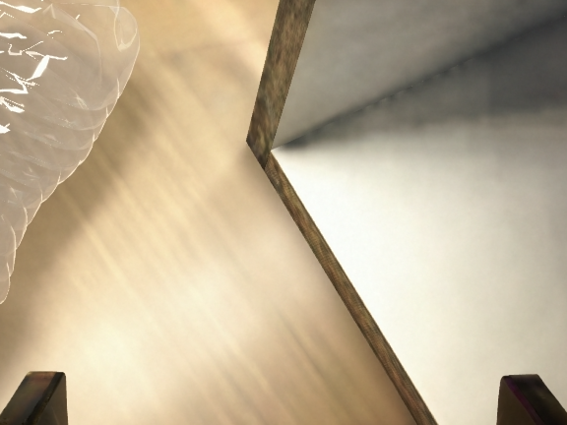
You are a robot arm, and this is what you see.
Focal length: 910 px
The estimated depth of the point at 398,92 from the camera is thirty-one centimetres.
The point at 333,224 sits twenty-eight centimetres from the camera.
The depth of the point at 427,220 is twenty-nine centimetres.
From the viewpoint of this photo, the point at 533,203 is thirty centimetres away.
